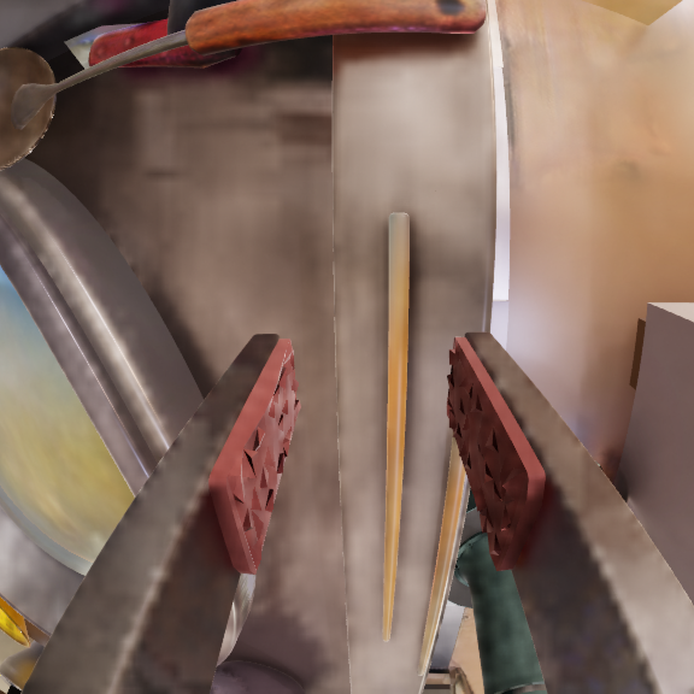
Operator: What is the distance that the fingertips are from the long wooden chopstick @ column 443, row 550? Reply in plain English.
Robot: The long wooden chopstick @ column 443, row 550 sits 16 centimeters from the gripper's fingertips.
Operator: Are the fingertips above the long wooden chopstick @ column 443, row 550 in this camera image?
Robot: Yes.
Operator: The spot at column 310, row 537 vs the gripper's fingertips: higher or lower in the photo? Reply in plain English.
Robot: The spot at column 310, row 537 is lower in the photo.
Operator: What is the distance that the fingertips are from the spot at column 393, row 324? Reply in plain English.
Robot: The spot at column 393, row 324 sits 8 centimeters from the gripper's fingertips.
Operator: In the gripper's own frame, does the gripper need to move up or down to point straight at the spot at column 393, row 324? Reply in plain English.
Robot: In the gripper's own frame, pointing straight at the spot at column 393, row 324 requires the gripper to move down.
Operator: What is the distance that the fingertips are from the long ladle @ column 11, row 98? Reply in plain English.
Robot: The long ladle @ column 11, row 98 sits 35 centimeters from the gripper's fingertips.
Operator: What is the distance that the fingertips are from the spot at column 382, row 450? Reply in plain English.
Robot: The spot at column 382, row 450 sits 12 centimeters from the gripper's fingertips.
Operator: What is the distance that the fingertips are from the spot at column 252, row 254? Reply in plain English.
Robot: The spot at column 252, row 254 sits 18 centimeters from the gripper's fingertips.
